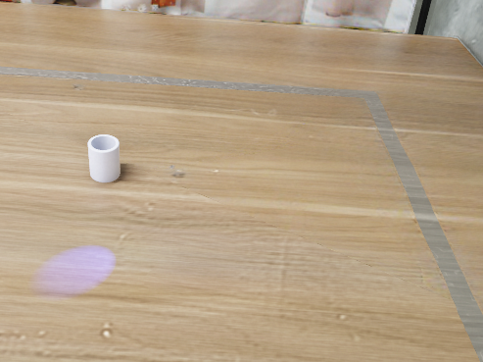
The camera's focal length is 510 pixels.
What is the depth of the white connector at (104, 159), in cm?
55.2
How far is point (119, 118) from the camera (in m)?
0.658
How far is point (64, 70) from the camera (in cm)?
74.7
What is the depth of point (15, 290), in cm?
44.1
